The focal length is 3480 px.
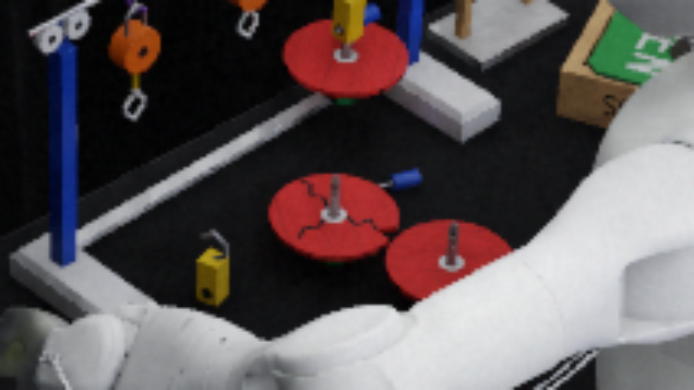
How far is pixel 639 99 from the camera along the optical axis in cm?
286.0

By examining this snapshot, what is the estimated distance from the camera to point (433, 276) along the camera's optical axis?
325.3 cm

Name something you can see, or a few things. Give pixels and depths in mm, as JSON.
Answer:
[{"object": "yellow block", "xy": [211, 276], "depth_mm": 3258}, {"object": "cracked platter", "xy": [306, 221], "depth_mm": 3307}]

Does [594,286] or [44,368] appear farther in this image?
[44,368]

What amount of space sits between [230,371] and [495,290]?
0.693ft

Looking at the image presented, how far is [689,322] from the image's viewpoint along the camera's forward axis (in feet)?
8.745

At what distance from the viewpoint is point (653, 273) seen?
8.664 feet

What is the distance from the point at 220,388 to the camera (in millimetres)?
2619

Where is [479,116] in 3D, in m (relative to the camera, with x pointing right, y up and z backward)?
(0.133, 0.079, -3.490)

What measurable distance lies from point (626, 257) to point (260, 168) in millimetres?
887

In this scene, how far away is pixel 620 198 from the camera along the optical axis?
8.699ft

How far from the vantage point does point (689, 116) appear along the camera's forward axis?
9.149 ft

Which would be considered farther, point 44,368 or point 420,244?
point 420,244

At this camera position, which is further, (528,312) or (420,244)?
(420,244)

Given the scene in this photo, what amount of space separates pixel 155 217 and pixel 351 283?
8.26 inches

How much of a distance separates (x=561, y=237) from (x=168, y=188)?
841 millimetres

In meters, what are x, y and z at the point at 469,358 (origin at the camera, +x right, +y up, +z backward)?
(0.090, -0.120, -2.545)

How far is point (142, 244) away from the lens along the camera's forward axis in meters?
3.345
